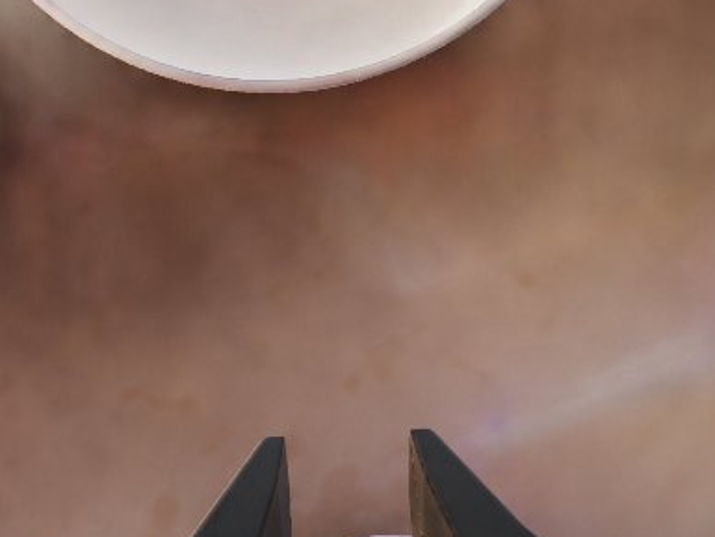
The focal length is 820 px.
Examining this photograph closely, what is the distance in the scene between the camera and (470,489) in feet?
0.30

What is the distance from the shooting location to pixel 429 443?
0.346ft

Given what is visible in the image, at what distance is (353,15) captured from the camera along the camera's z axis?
185mm

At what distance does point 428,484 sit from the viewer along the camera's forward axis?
0.306ft

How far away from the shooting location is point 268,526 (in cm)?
8.7

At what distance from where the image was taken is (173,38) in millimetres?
171

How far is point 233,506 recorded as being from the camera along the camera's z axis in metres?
0.09
